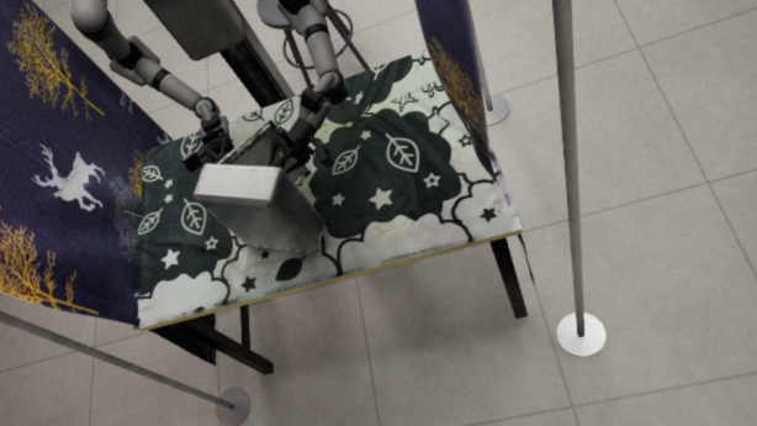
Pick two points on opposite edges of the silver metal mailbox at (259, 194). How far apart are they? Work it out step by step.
True size ~ 30.7 cm
Endpoints: (228, 153), (302, 251)
Size in pixels = sqrt((302 - 228)**2 + (251 - 153)**2) = 123 px
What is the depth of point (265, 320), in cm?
239.7
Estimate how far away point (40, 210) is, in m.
1.474
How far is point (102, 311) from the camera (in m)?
1.583
